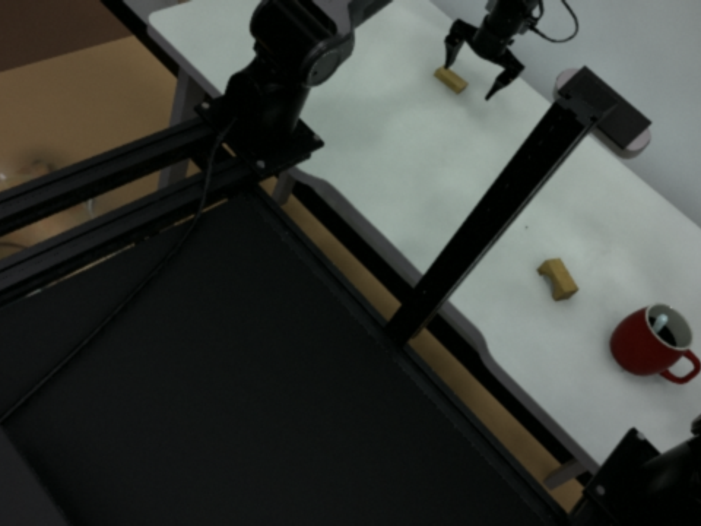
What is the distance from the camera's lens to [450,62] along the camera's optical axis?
1.263 m

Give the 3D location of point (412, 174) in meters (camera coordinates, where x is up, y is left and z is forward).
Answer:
(0.144, -0.101, 1.136)

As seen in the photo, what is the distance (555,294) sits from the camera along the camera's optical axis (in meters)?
1.072

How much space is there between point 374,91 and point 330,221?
829 mm

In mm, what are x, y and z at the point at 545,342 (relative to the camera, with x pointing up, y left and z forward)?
(-115, -282, 1021)

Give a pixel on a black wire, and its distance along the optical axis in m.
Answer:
(92, 333), 0.637 m

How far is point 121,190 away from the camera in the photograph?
6.193ft

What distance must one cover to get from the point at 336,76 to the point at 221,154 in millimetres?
441

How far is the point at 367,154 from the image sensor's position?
1.127 meters

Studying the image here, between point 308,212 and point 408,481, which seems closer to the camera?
point 408,481

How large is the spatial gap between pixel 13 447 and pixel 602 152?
1.179 metres

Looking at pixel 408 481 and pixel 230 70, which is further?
pixel 230 70

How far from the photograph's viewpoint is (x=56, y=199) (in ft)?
2.280

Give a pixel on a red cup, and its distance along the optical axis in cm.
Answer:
(641, 361), 100.2 cm

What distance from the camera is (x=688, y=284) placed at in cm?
121.1

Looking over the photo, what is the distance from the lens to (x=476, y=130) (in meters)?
1.263

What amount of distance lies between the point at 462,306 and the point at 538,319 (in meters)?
0.124

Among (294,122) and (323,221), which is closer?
(294,122)

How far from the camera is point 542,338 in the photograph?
102.4 centimetres

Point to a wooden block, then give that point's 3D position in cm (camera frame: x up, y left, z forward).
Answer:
(558, 276), at (-2.1, -31.5, 106.9)
